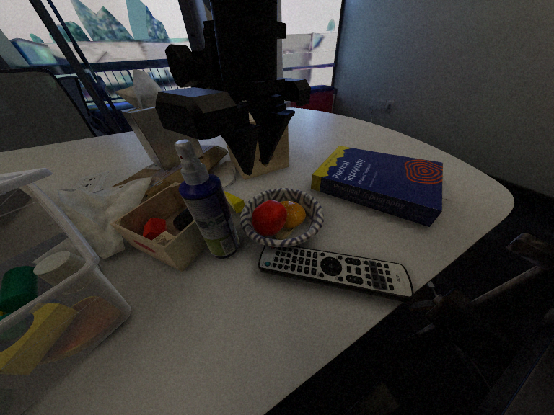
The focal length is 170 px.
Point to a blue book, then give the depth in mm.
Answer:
(379,181), 362 mm

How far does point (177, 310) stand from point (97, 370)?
8.8cm

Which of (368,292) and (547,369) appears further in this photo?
(368,292)

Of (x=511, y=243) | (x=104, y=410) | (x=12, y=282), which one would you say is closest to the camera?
(x=511, y=243)

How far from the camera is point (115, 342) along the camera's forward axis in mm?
211

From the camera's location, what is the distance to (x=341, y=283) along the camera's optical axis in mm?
229

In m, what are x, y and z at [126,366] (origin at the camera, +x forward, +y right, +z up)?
(0.194, -0.169, -0.178)

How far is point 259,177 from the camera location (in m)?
0.48

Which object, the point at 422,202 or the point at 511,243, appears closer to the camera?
the point at 511,243

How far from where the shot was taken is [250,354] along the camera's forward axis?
19.6 cm

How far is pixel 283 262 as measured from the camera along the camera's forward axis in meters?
0.26

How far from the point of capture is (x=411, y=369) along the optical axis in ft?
2.35

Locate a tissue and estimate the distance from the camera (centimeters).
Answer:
(143, 79), 38.1 centimeters

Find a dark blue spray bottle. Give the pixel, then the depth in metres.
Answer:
[219,228], 0.247 metres

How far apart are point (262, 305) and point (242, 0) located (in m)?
0.31

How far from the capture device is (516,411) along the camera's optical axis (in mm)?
65

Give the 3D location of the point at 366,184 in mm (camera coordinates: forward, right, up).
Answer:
(357, 185, 47)

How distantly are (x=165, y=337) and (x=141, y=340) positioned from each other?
29mm

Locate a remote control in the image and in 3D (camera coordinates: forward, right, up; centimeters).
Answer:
(326, 273), at (23.9, 6.8, -9.1)

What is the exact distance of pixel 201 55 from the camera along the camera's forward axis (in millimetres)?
174

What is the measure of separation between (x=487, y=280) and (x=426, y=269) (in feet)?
4.01
